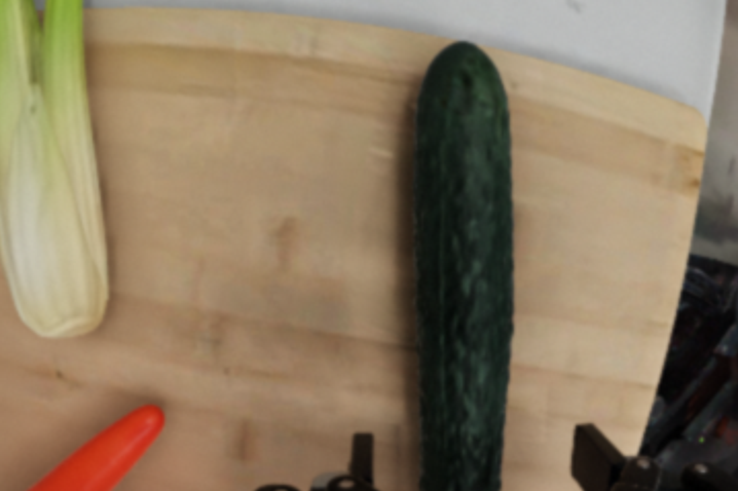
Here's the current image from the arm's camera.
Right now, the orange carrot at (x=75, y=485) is 0.191 metres from the gripper tips.
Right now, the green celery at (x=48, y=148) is 0.217 metres from the gripper tips.
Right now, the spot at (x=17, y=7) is 0.291 metres from the gripper tips.
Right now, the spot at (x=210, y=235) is 0.145 metres from the gripper tips.
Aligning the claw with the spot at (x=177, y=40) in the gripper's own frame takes 0.130 metres left and 0.174 metres up.
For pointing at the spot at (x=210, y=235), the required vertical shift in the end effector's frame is up.
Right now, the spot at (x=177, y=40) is 0.222 metres from the gripper tips.
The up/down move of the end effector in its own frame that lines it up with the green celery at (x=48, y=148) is 0.123 metres up.
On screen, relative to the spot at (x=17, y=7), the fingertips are lower.
